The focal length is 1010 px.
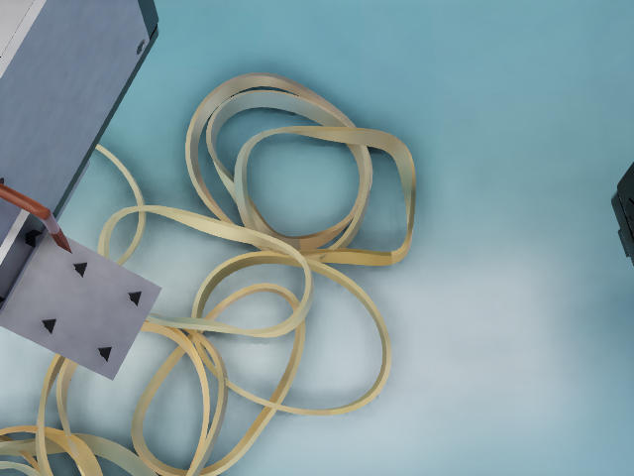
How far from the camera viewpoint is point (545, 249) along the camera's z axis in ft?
1.385

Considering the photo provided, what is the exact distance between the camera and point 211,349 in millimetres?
395

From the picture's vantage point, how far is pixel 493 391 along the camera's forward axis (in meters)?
0.412

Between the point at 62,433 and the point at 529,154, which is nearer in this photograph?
the point at 62,433

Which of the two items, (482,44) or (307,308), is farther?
(482,44)

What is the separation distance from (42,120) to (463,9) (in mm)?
260

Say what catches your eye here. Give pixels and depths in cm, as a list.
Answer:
- beige rubber band (233, 101): 41.4 cm

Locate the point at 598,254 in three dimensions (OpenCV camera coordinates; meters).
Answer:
(0.118, 0.007, 0.423)

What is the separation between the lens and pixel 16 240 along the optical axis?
0.776ft

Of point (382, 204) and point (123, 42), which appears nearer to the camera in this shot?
point (123, 42)

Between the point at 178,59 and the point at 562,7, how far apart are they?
16.7 cm

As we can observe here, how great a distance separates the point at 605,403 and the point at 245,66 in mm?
204

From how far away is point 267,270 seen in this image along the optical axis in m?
0.414

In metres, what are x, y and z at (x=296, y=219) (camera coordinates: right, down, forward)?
(-0.008, -0.008, 0.418)

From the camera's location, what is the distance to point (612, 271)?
422mm

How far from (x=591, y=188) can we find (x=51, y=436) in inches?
9.53

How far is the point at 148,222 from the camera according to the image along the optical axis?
1.359 ft

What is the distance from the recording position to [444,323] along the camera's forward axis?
0.415 metres
